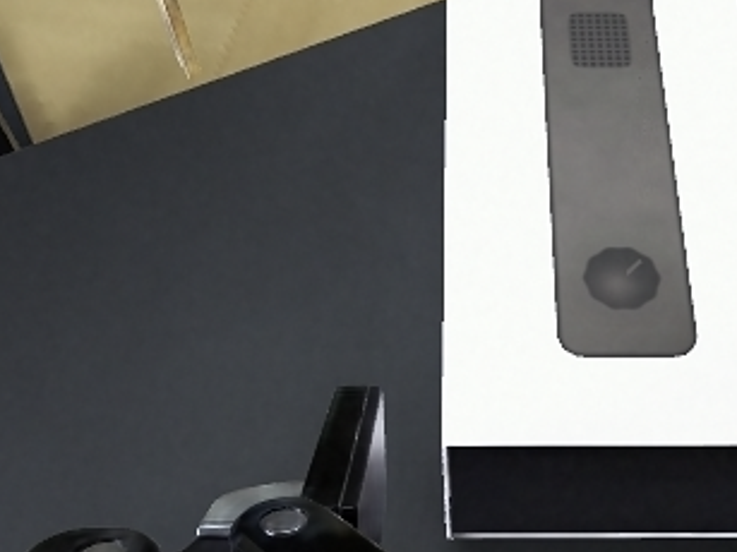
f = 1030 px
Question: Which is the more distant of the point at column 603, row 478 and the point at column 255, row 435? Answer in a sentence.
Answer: Of the point at column 603, row 478 and the point at column 255, row 435, the more distant from the viewpoint is the point at column 255, row 435.

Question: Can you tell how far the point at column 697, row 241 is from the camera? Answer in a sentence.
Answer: Along the camera's viewing axis, the point at column 697, row 241 is 18.8 centimeters out.

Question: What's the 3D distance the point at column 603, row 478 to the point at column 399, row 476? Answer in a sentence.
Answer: The point at column 603, row 478 and the point at column 399, row 476 are 5.0 centimeters apart.

